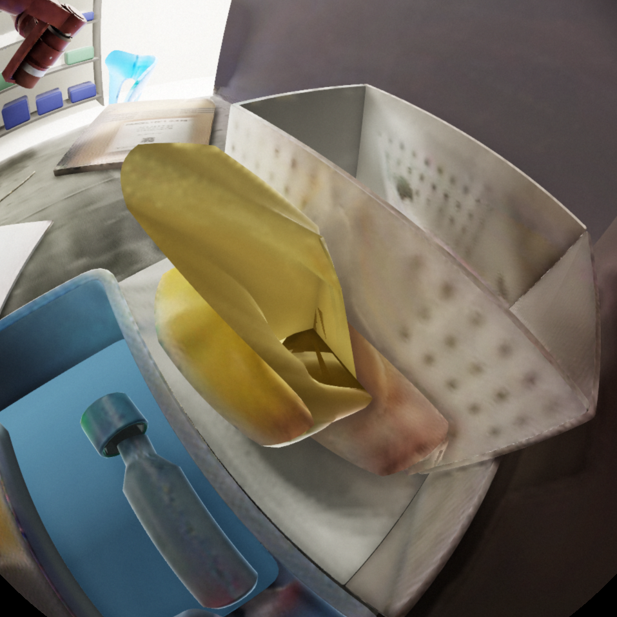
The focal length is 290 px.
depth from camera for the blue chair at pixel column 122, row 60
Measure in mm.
521
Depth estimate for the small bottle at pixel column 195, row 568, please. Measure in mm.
91
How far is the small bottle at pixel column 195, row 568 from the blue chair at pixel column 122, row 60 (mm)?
1088
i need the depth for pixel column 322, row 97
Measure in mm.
215
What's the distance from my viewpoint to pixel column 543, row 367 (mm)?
83
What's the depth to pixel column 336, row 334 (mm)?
164
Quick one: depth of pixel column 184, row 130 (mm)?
361
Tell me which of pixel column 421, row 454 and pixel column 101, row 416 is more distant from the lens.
pixel column 421, row 454
